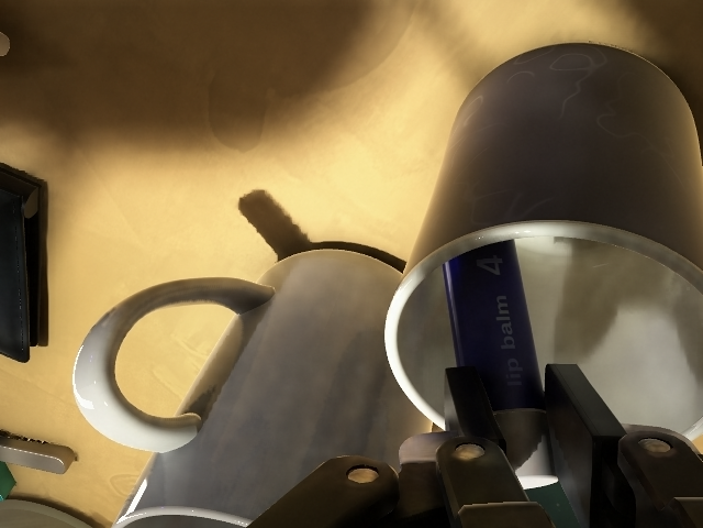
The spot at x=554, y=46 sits 0.210 m from the camera.
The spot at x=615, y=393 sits 0.194 m from the camera.
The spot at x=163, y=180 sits 0.286 m from the camera.
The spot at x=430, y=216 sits 0.180 m from the camera.
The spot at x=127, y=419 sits 0.201 m from the camera.
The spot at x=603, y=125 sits 0.174 m from the camera.
